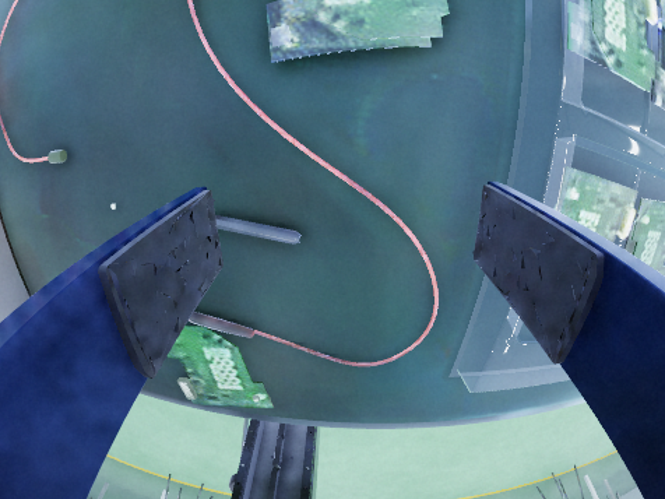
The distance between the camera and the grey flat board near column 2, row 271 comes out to 177 mm.
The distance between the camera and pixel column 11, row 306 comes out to 194 mm.
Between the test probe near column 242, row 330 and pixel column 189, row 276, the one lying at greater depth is the test probe near column 242, row 330.
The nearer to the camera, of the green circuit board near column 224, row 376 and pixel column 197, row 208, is pixel column 197, row 208.
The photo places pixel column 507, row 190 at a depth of 74 mm.
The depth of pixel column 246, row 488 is 423 mm.
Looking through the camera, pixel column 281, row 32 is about 110 mm away.
